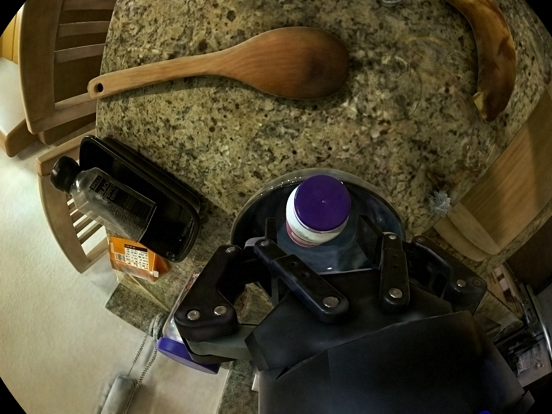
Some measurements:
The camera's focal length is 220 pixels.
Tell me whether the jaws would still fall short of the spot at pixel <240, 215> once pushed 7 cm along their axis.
No.
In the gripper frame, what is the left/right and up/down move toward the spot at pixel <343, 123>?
3.4 cm right, then 7.9 cm up.
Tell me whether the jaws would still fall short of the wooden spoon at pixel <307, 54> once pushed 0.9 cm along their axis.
Yes.
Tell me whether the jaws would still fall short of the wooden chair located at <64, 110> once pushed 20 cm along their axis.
No.
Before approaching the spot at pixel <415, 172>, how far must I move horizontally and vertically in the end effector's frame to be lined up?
12.1 cm right, then 3.6 cm up.
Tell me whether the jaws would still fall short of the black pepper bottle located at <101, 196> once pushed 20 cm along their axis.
No.
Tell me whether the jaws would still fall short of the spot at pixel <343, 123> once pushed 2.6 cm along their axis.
Yes.
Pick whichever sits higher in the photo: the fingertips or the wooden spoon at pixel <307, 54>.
The wooden spoon at pixel <307, 54>.
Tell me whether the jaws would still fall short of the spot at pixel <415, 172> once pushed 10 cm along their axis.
No.
